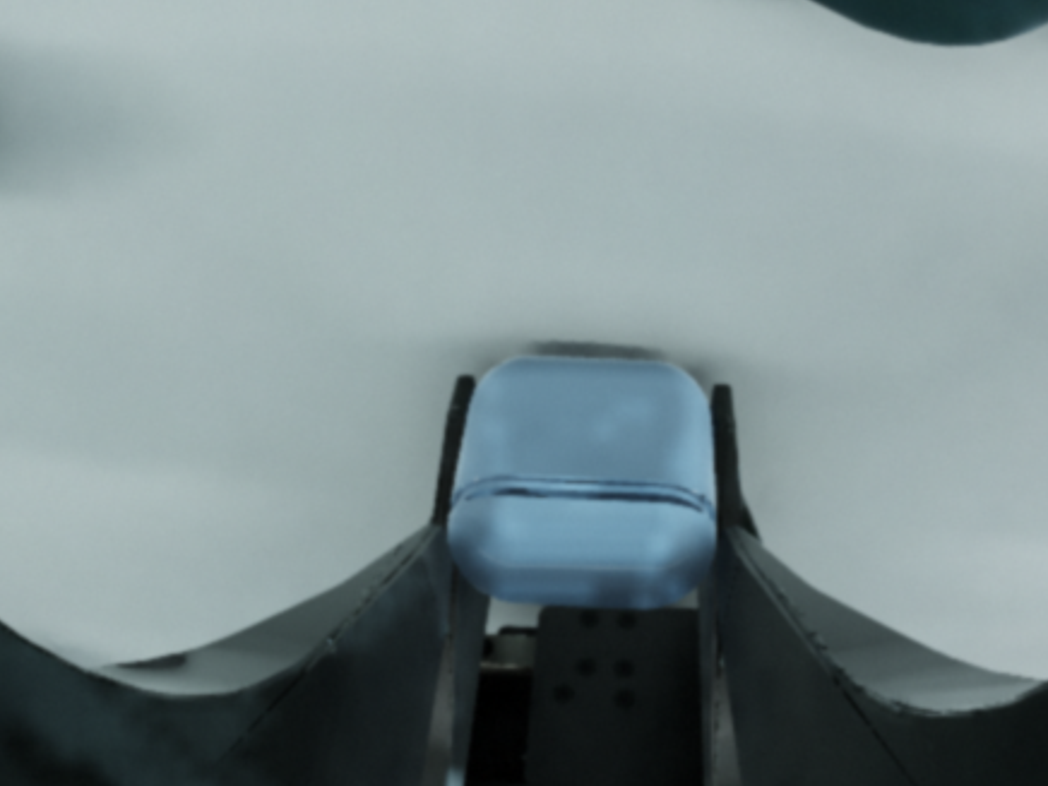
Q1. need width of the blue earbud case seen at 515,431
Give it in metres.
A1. About 0.043 m.

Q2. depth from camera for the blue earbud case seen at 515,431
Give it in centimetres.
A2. Roughly 14.7 cm from the viewpoint.

